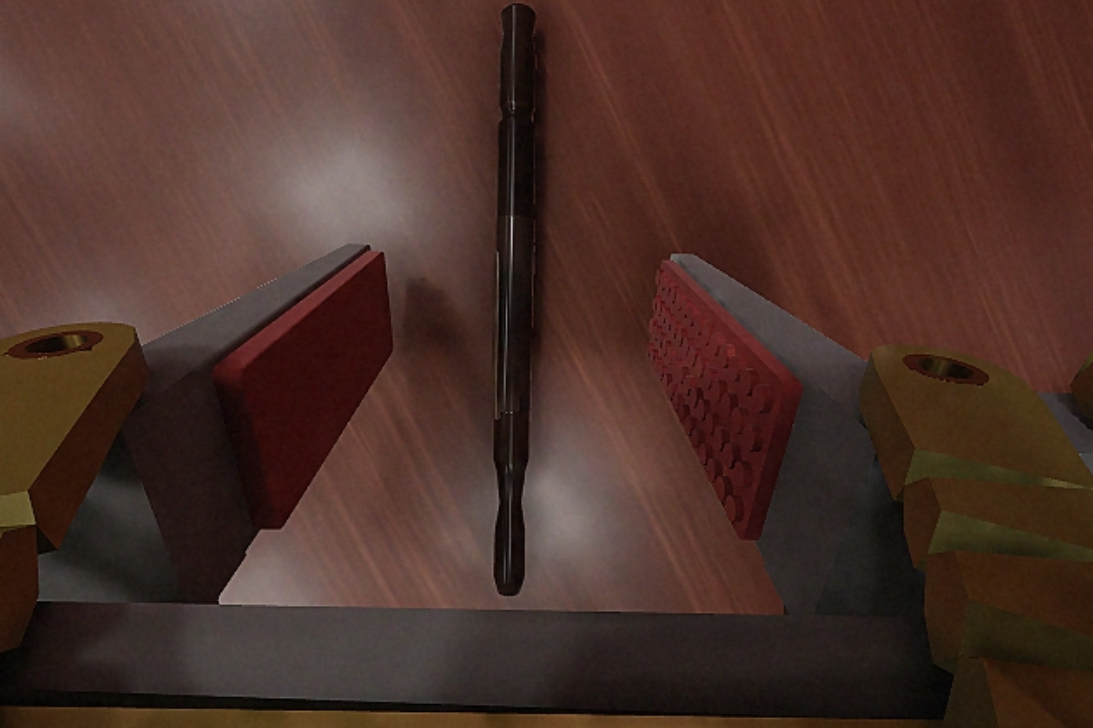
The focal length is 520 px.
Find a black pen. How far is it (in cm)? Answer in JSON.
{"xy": [510, 350], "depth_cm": 11.7}
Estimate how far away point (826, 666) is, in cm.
2.5
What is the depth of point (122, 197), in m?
0.121
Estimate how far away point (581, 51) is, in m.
0.119
